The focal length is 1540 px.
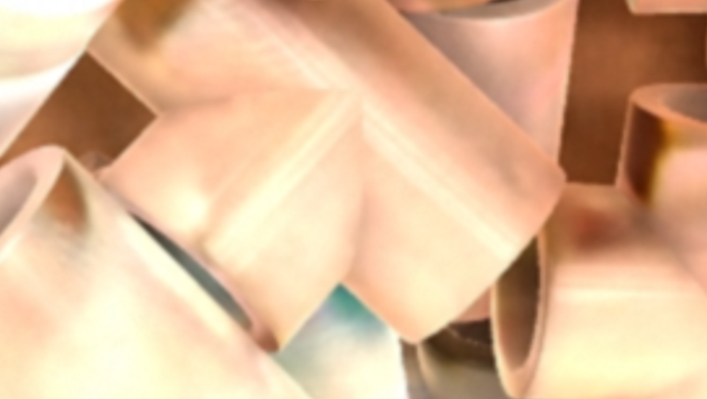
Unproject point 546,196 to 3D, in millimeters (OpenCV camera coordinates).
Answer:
(26, 0, 209)

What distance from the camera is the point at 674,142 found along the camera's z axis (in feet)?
0.717

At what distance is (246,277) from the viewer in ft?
0.642

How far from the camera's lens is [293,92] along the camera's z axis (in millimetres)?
201

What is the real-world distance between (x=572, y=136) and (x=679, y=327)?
0.062m

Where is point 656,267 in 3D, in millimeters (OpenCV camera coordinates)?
(44, 10, 221)

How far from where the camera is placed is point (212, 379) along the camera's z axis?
20.0 cm

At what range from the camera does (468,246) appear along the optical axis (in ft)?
0.670

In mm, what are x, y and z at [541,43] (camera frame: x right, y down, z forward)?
(28, -23, 226)

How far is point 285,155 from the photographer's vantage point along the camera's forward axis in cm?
19.8

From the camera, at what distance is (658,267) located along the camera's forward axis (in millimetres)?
221

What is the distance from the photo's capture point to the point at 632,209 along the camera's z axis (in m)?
0.226

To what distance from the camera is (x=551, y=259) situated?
218 mm
